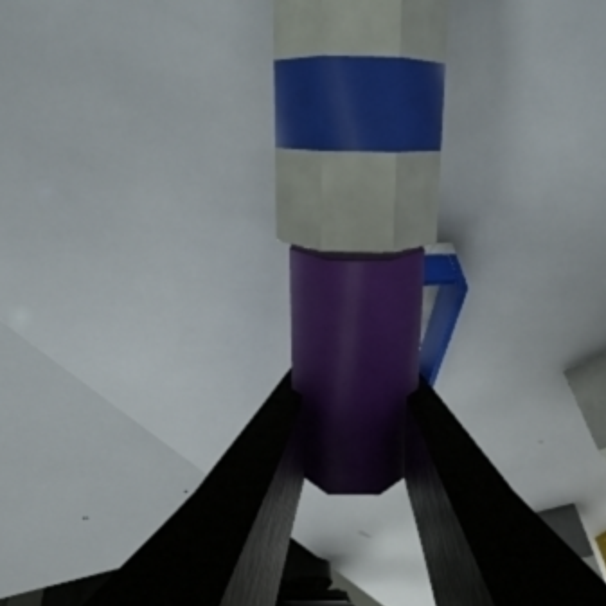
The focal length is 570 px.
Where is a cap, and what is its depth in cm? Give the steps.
Position in the image: (353, 416)
Edge pixels: (291, 369), (418, 371)
Size in pixels = √((418 - 291)² + (371 - 369)²) = 127 px
Real size ≈ 2.4 cm
Distance from the camera = focal length × real size / size in pixels = 570 × 2.4 / 127 = 10.8 cm
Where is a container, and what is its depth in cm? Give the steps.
Position in the image: (344, 99)
Edge pixels: (275, 95), (444, 95)
Size in pixels = 444 - 275 = 169 px
Real size ≈ 2.8 cm
Distance from the camera = focal length × real size / size in pixels = 570 × 2.8 / 169 = 9.4 cm
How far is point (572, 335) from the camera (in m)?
0.282
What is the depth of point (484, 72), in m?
0.169
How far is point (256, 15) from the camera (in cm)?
14.8
